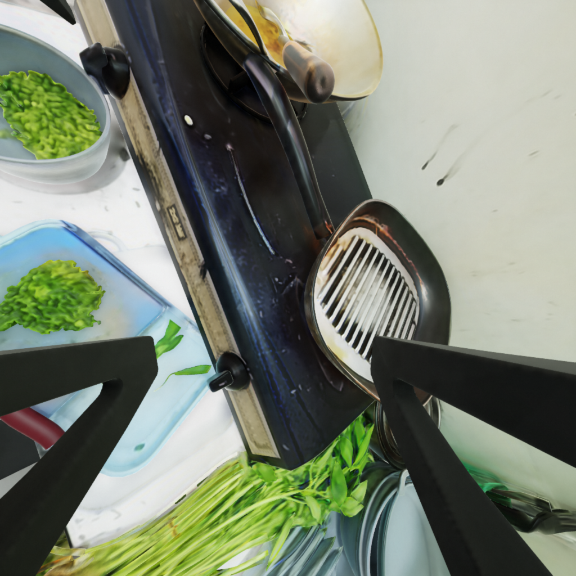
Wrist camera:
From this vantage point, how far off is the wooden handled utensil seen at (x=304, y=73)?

About 13.9 centimetres.

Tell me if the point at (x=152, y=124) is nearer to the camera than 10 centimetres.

no

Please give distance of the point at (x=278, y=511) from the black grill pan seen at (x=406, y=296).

About 38.5 centimetres, straight-line.

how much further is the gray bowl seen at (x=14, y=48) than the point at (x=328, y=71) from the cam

11.1 centimetres, approximately.

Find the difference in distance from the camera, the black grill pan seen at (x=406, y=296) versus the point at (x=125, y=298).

Around 9.5 centimetres deeper.

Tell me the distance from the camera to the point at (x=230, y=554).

Maybe 26.7 centimetres.

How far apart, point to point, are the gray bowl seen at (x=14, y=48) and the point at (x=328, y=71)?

Best guess: 39.0 centimetres.

